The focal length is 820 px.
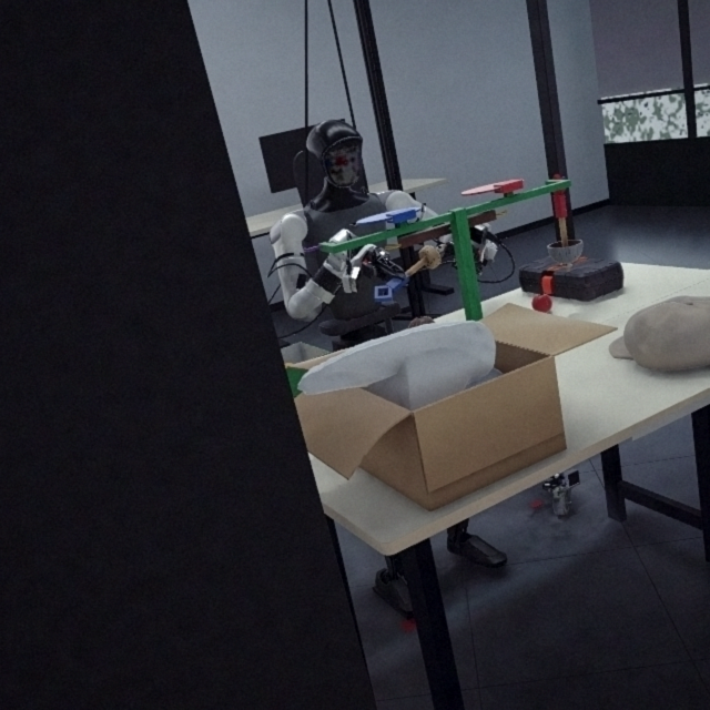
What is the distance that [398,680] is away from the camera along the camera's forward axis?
6.394ft

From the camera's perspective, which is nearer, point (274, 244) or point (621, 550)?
point (274, 244)

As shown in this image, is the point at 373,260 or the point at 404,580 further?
the point at 404,580

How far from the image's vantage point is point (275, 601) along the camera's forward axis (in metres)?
0.974

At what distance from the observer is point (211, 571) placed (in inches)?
36.44

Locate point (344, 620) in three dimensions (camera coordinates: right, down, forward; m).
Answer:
(-0.013, 0.335, 1.027)

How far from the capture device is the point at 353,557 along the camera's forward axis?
2514mm

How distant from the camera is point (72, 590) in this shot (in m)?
0.851

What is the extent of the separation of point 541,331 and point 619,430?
19.0 centimetres

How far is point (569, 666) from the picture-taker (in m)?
1.880

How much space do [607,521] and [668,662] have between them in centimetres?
62.3

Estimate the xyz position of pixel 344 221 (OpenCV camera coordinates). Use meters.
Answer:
(-0.025, -0.319, 1.946)

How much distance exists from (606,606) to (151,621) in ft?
4.849

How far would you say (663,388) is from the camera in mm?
1348

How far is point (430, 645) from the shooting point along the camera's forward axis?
116.3cm

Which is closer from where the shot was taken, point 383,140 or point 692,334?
point 692,334

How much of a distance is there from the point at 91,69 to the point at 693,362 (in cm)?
106.5
